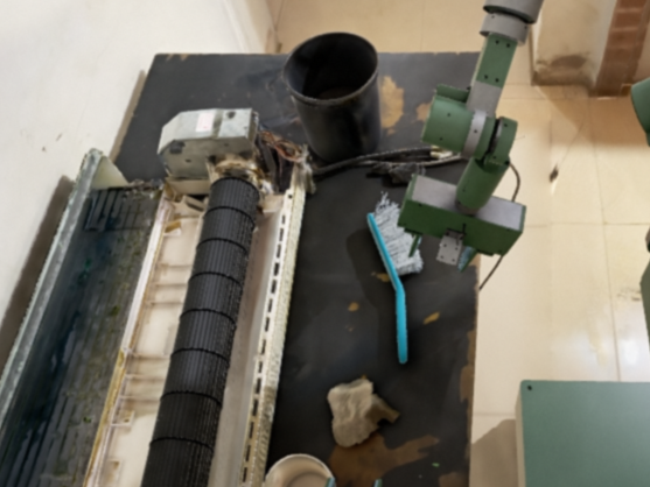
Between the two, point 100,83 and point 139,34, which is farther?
point 139,34

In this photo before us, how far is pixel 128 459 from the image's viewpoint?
108.1 centimetres

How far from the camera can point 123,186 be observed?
1.366m

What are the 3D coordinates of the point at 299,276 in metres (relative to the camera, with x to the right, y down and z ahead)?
(-0.046, 0.061, 1.217)

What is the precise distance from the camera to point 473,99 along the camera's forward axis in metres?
0.696

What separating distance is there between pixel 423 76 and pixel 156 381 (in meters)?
0.828

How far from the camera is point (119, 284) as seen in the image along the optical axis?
1242 mm

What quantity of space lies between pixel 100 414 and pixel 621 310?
1425 millimetres

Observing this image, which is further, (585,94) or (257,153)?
(585,94)

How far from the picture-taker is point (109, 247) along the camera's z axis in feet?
4.246

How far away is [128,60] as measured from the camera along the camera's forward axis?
1.583 meters

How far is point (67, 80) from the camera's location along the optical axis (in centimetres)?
134.9

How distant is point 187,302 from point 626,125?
1716 millimetres

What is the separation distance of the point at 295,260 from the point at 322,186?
17.1 centimetres

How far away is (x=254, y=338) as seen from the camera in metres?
1.100

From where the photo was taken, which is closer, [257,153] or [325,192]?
[257,153]

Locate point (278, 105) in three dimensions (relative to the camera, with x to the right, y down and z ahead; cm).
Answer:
(-10.0, -30.1, 145.0)
